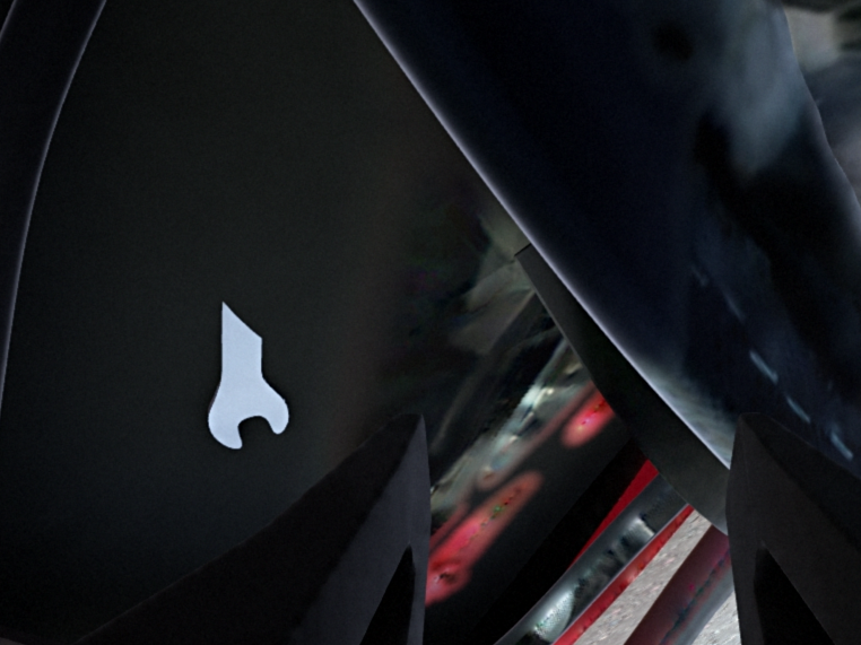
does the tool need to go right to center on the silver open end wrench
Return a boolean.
False

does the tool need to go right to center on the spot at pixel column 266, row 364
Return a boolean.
False

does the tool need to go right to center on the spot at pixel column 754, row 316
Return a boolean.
True

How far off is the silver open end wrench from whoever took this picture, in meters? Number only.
0.252

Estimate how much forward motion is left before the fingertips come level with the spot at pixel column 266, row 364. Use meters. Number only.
0.126

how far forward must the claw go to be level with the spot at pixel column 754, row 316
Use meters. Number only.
0.052

